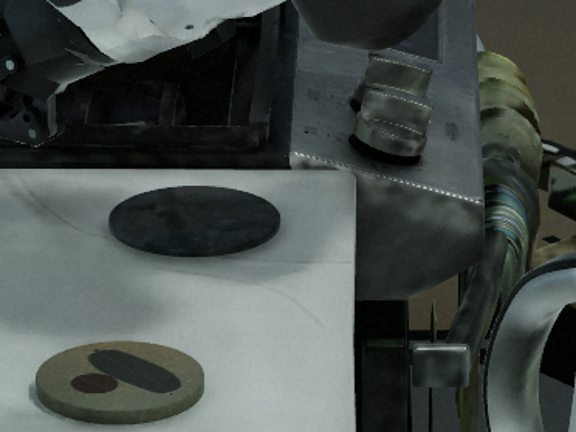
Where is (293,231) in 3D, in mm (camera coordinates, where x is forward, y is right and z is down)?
(2591, 3, 10)

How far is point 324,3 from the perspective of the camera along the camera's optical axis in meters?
2.393

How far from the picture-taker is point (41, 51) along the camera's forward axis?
7.863 ft

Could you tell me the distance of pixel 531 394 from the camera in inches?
80.00

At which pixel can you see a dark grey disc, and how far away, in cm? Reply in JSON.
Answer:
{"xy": [157, 222], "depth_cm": 258.8}

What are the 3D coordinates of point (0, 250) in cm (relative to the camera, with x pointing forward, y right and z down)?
(256.3, -18.4, 2.2)

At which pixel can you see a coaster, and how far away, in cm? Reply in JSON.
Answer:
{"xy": [84, 375], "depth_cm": 235.9}

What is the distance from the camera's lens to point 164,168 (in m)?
2.696

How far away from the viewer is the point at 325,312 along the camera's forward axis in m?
2.471

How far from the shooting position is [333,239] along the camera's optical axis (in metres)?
2.579

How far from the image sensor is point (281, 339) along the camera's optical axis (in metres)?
2.432

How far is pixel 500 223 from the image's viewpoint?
295.6 cm
